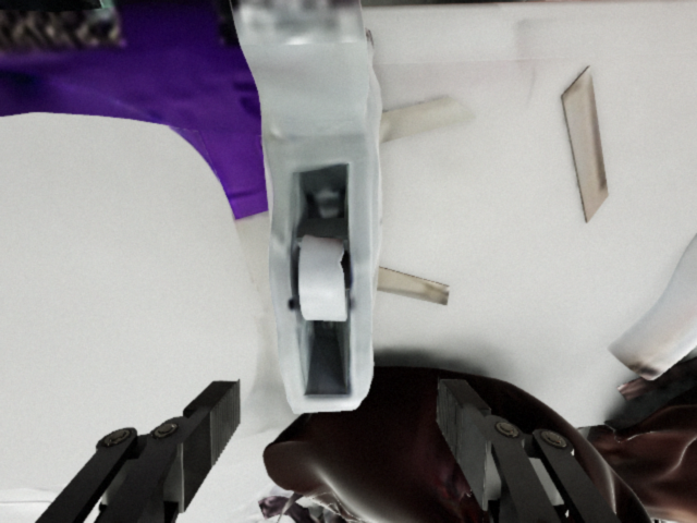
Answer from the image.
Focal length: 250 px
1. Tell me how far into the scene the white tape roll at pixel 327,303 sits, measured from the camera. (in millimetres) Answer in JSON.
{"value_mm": 123}
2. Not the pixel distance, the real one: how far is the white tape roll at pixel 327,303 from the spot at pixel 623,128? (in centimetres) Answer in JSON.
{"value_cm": 25}
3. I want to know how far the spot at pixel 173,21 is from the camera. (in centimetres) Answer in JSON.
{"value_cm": 14}
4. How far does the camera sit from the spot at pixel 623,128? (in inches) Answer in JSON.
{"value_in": 7}
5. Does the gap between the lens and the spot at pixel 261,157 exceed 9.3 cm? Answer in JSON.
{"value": true}
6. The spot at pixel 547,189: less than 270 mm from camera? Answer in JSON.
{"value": true}
